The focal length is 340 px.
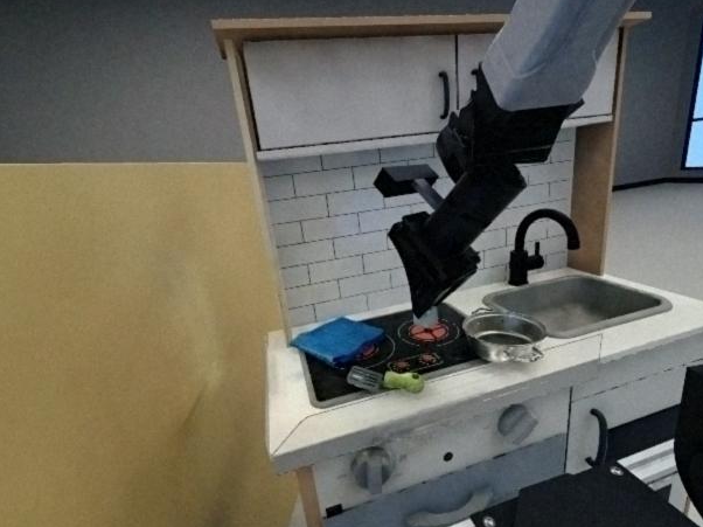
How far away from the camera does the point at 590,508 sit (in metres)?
0.24

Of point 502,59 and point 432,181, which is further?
point 432,181

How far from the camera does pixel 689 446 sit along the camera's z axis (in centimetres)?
13.9

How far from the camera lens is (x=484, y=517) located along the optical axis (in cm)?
25.1

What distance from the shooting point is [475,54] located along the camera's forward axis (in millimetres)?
497

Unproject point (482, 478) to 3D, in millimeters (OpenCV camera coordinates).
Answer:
(165, 270, 419)

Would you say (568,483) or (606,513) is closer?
(606,513)

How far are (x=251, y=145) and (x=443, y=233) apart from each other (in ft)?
0.90

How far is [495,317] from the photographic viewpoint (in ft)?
1.60

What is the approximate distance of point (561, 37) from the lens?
0.681ft

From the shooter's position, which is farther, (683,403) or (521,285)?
(521,285)

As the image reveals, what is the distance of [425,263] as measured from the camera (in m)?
0.40

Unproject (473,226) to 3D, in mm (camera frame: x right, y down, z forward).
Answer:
(129, -39, 357)

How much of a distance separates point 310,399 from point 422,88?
447 millimetres

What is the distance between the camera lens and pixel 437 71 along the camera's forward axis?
0.49m

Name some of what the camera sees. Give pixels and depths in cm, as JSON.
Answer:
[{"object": "metal pot", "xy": [506, 338], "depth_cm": 47.0}, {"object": "cupboard door", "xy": [385, 91], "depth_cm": 47.7}, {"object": "oven knob", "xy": [374, 471], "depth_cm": 34.9}, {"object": "blue cloth", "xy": [333, 338], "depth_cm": 51.5}, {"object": "spatula", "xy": [392, 381], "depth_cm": 38.9}]

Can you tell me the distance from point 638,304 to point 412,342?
40.1 centimetres

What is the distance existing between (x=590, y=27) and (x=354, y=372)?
0.37 m
